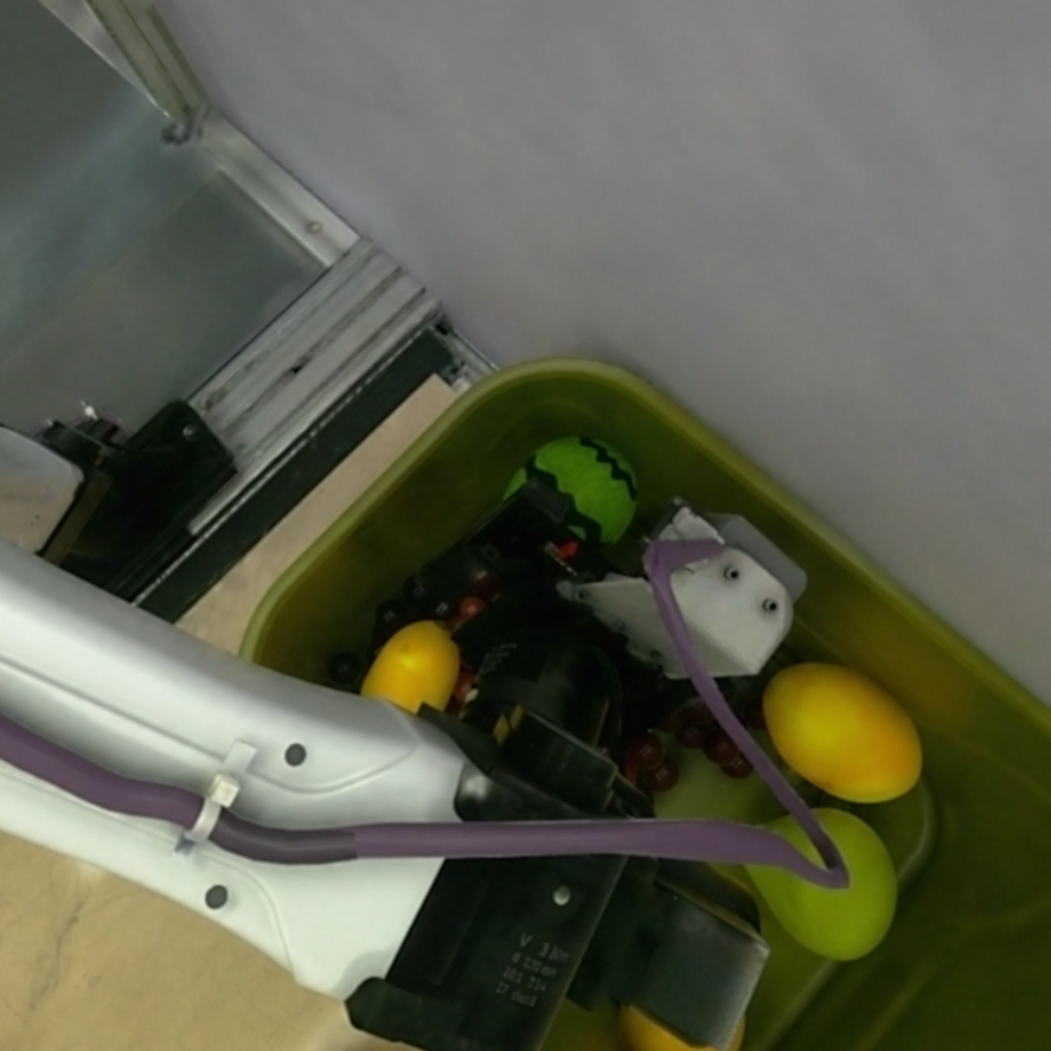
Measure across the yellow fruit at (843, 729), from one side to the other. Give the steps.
Actual size: about 6.5 cm
Opposite edges: (807, 779), (877, 686)
Size in pixels = sqrt((877 - 807)^2 + (779 - 686)^2) = 116 px
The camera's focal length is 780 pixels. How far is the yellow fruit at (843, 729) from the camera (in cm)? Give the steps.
Depth = focal length * actual size / size in pixels = 780 * 6.5 / 116 = 43.7 cm
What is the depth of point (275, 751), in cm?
17.8
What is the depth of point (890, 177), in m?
0.19
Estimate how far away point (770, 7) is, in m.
0.18
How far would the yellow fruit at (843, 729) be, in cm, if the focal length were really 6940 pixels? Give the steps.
Depth = focal length * actual size / size in pixels = 6940 * 6.5 / 116 = 388.9 cm
